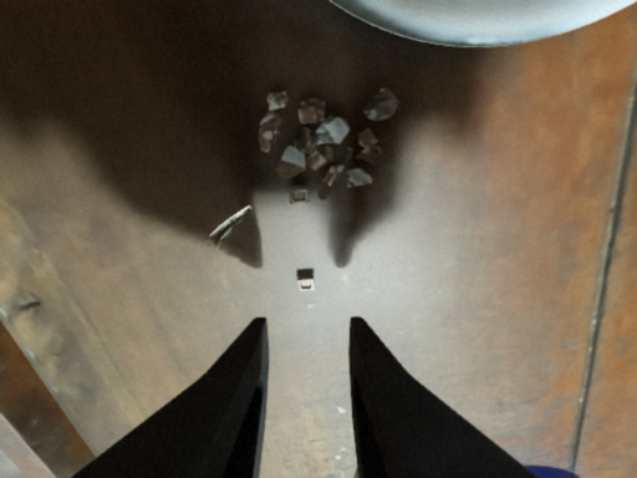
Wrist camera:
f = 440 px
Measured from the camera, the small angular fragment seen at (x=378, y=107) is 11 cm away.
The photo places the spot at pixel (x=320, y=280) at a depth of 14 cm.
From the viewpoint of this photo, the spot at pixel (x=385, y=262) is 13 cm away.
